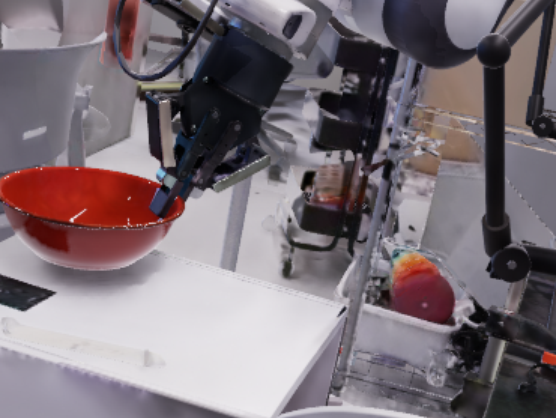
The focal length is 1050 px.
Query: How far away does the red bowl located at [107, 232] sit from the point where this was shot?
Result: About 83.8 cm.
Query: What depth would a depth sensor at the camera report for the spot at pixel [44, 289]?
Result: About 85.8 cm.
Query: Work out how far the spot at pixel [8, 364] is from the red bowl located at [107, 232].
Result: About 13.9 cm, straight-line.
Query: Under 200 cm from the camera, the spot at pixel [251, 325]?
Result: yes
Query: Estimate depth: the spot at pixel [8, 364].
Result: It's about 74.9 cm away.
